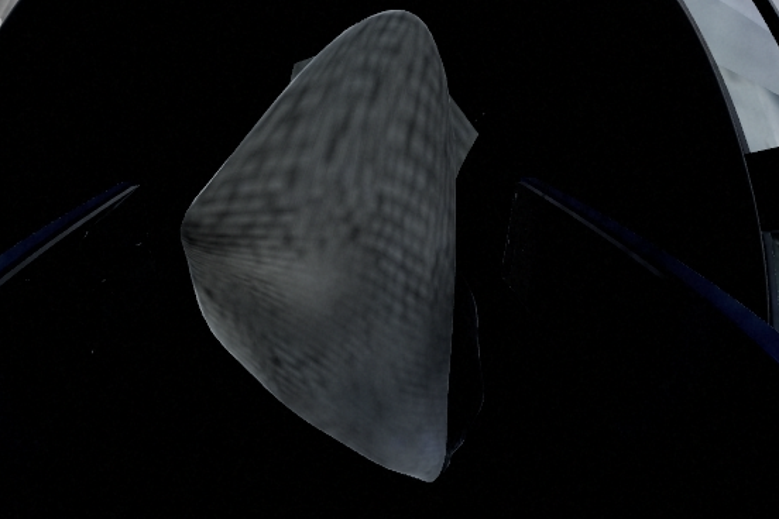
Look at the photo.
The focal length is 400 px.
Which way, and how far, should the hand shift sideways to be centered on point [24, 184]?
About 136 millimeters left, I think.
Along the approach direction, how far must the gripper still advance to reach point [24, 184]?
Point [24, 184]: 57 millimeters.
